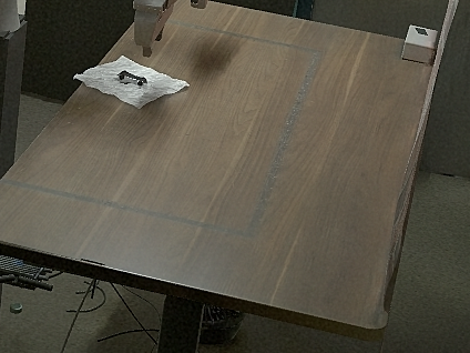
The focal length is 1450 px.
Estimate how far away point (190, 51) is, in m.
3.483
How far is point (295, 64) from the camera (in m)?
3.479
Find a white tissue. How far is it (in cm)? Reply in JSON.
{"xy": [139, 94], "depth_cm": 319.3}
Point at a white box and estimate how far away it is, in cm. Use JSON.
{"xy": [420, 49], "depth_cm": 357.3}
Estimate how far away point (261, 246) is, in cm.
261.1
